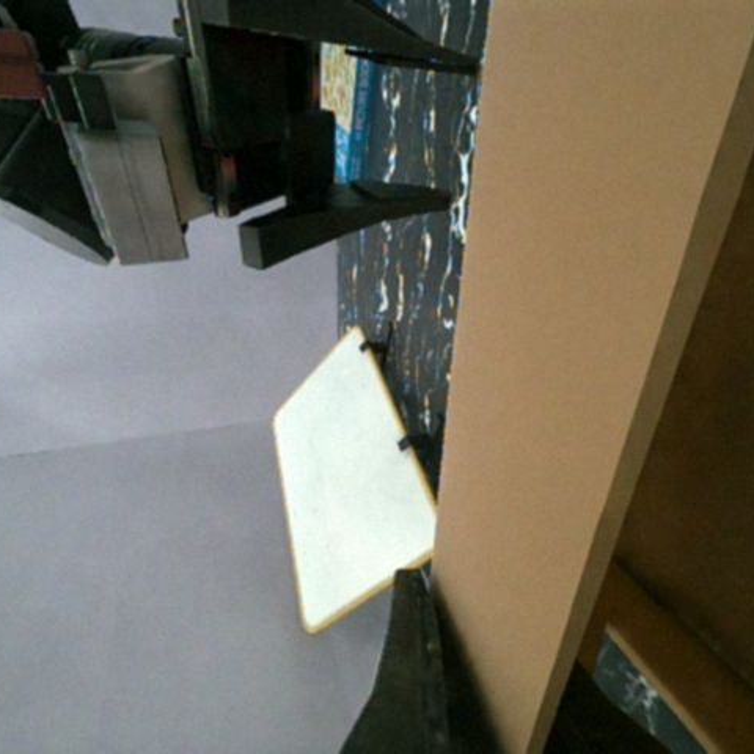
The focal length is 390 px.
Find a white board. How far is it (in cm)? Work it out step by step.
Location: (351, 437)
Opposite edges: (336, 344), (374, 595)
Span in the image = √((374 - 336)² + (595 - 344)²) = 254 px
Actual span ≈ 30.0 cm
Depth = focal length · actual span / span in the image = 390 · 30.0 / 254 = 46.1 cm
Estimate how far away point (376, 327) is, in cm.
52.4
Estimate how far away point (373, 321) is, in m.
0.534
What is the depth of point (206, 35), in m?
0.141
